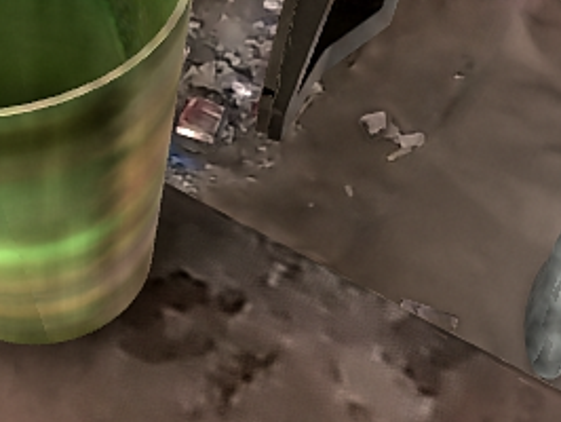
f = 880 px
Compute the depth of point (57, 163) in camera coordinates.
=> The camera depth at point (57, 163) is 13.6 cm.
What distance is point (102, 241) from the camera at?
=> Measured from the camera, point (102, 241) is 16.4 cm away.
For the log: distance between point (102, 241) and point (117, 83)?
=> Between point (102, 241) and point (117, 83), the distance is 4.3 cm.
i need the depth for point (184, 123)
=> The distance from the camera to point (184, 123) is 179.8 cm.
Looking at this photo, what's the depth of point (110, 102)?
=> Along the camera's viewing axis, point (110, 102) is 13.1 cm out.
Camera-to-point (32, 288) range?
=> Relative to the camera, point (32, 288) sits at a depth of 16.8 cm.
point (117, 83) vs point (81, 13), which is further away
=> Given point (117, 83) and point (81, 13), the farther one from the lens is point (81, 13).
